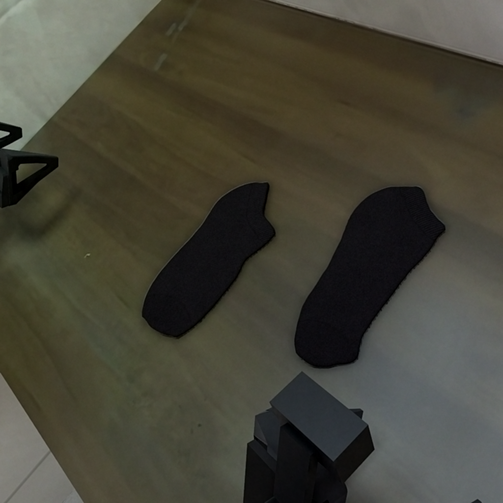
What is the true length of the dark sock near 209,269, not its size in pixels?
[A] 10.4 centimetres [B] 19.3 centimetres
[B]
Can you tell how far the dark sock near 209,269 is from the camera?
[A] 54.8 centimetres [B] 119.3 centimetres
[A]
